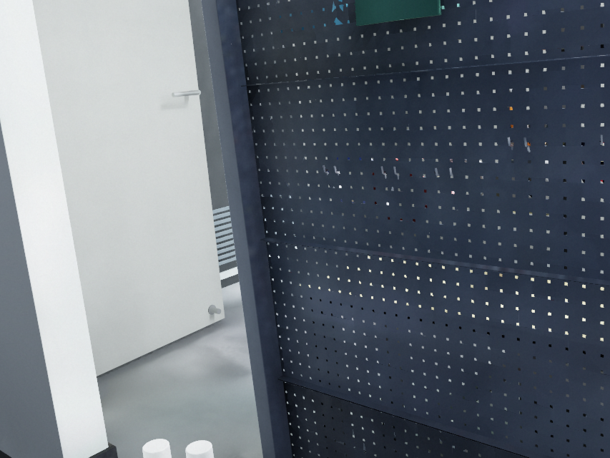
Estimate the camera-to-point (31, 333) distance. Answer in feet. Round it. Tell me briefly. The camera is separated from point (31, 333) by 6 ft.
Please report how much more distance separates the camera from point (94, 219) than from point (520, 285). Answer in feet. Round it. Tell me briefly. From the camera, point (94, 219) is more distant than point (520, 285) by 5 ft.
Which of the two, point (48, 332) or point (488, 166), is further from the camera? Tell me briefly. Comparing point (488, 166) and point (48, 332), the more distant object is point (48, 332).
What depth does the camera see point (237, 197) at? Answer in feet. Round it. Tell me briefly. The estimated depth of point (237, 197) from the camera is 4 ft.
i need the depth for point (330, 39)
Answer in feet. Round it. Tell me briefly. Measured from the camera, point (330, 39) is 4 ft away.
